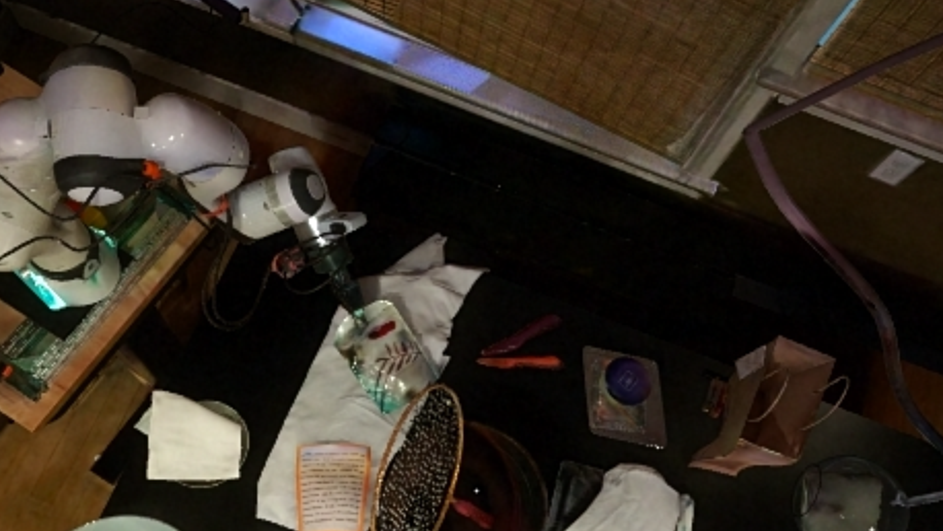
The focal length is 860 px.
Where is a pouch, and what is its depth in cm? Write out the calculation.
Location: (383, 359)
Endpoints: (354, 376), (413, 335)
Size in pixels = √((413 − 354)² + (376 − 335)²) = 72 px
Physical size ≈ 14.3 cm
Depth = focal length × physical size ÷ size in pixels = 860 × 14.3 ÷ 72 = 170.8 cm
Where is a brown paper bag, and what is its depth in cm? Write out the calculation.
Location: (779, 429)
Endpoints: (750, 465), (805, 345)
Size in pixels = √((805 − 750)² + (465 − 345)²) = 132 px
Physical size ≈ 24.5 cm
Depth = focal length × physical size ÷ size in pixels = 860 × 24.5 ÷ 132 = 159.6 cm
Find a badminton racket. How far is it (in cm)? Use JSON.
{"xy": [456, 501], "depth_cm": 149.0}
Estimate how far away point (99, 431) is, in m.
2.39
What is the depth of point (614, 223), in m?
2.26
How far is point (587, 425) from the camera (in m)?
1.77
